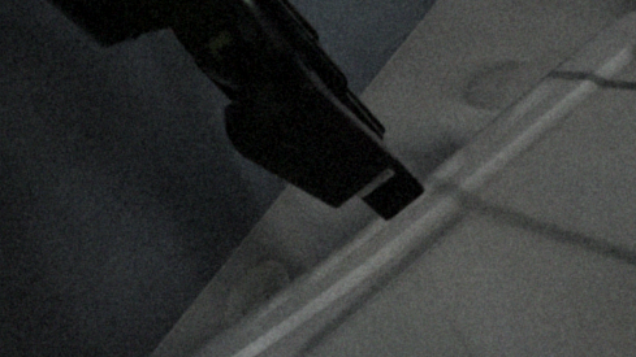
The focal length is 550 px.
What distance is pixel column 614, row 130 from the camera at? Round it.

10 in

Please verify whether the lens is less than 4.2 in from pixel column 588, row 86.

nope

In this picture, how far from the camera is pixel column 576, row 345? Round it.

8 in

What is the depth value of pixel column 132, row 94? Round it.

19 in

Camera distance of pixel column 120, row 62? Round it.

18 in

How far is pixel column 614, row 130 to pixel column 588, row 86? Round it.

1 in

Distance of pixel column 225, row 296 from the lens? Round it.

22 in

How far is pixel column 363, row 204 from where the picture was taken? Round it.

20 in

